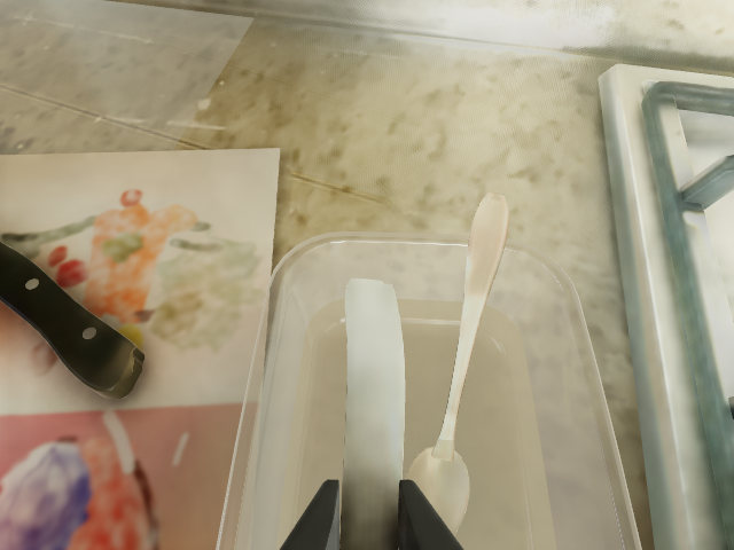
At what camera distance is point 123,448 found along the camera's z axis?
177 mm

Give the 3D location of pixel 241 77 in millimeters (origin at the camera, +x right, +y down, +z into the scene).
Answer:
(-85, -133, 309)

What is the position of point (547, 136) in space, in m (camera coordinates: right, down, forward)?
(0.110, -0.084, 0.280)

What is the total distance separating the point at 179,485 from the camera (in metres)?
0.17

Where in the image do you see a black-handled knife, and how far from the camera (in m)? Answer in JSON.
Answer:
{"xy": [48, 305], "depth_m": 0.195}

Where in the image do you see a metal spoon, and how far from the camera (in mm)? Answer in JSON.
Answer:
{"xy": [484, 252], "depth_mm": 165}

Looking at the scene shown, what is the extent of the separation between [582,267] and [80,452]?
0.767 feet

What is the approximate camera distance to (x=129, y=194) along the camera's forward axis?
24.8 cm

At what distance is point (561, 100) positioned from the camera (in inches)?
11.78

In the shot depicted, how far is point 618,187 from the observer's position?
25.1cm

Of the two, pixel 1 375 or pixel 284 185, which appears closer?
pixel 1 375

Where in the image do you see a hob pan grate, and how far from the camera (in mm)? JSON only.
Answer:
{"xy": [669, 159], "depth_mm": 237}

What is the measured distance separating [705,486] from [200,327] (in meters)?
0.20

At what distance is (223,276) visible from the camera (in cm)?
22.0

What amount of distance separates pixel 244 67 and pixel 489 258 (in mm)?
241

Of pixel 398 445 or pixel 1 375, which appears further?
pixel 1 375

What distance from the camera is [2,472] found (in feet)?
0.57

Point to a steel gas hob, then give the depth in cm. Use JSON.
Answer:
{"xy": [674, 518], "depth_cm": 16.0}

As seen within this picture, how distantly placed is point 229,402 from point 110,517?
5.5 cm

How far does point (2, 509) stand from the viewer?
0.17m

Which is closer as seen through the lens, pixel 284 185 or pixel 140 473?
pixel 140 473

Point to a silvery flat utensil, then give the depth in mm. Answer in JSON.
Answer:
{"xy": [366, 527], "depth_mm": 101}
